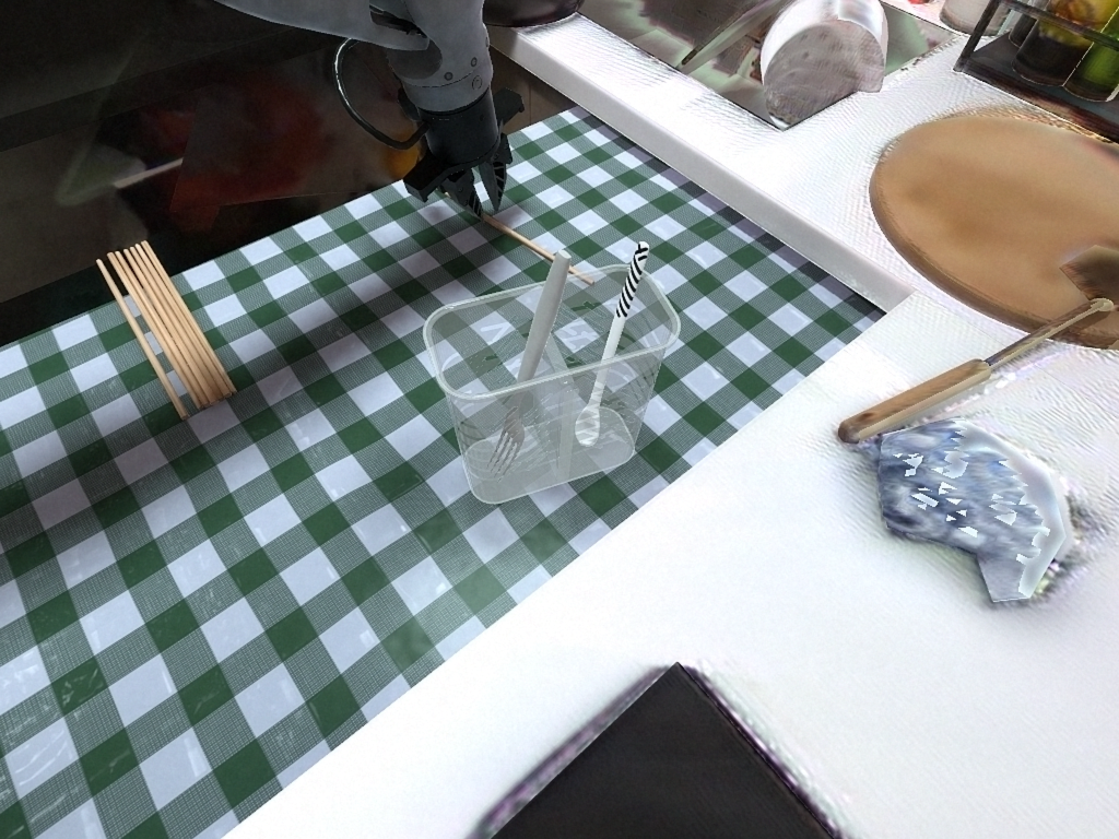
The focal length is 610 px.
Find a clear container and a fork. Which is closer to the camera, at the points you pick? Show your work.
Clear container: at (562, 457), depth ≈ 45.9 cm
Fork: at (563, 258), depth ≈ 35.9 cm
Comparison: 35.9 < 45.9
Closer to the camera: fork
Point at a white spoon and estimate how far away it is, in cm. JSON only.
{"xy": [626, 295], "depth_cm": 42.4}
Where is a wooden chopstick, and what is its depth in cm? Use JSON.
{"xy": [156, 264], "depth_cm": 61.9}
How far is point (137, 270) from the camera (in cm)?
61.4
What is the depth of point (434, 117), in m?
0.515
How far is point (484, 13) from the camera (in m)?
0.789
